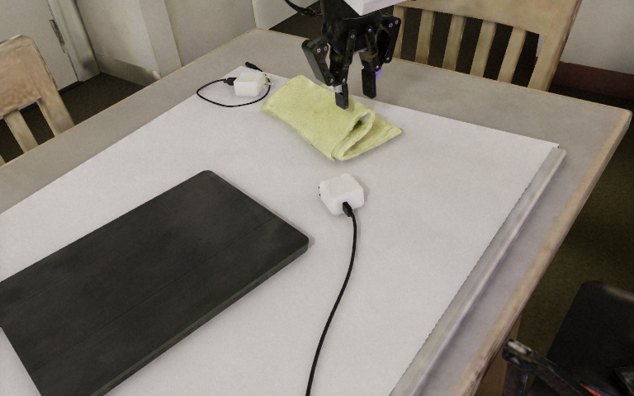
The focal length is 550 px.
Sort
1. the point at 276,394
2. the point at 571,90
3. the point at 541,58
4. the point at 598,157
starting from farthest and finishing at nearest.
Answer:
the point at 571,90 → the point at 541,58 → the point at 598,157 → the point at 276,394

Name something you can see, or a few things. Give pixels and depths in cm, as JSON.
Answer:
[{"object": "white charger", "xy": [332, 190], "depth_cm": 68.2}, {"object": "black laptop", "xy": [104, 294], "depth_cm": 60.0}, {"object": "black charging cable", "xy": [344, 285], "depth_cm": 59.1}, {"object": "yellow green cloth", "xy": [314, 110], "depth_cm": 82.5}]

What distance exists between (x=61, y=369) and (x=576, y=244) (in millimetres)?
1518

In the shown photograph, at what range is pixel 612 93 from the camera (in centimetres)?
227.8

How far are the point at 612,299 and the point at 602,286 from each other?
19mm

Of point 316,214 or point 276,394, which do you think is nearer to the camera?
point 276,394

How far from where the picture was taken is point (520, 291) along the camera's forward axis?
1.896 feet

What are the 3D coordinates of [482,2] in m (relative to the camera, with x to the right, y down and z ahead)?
(0.302, -0.358, 1.012)

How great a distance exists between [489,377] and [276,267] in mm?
752

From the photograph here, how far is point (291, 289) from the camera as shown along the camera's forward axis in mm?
600

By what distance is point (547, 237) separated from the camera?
636 mm

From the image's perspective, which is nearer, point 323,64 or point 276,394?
point 276,394

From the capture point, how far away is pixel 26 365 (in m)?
0.535

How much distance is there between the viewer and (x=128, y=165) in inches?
32.34

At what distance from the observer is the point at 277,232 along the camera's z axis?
651 millimetres

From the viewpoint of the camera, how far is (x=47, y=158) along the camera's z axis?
866 millimetres

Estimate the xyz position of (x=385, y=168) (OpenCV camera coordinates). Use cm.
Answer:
(9.4, -4.0, 75.4)

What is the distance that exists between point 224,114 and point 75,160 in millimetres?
242
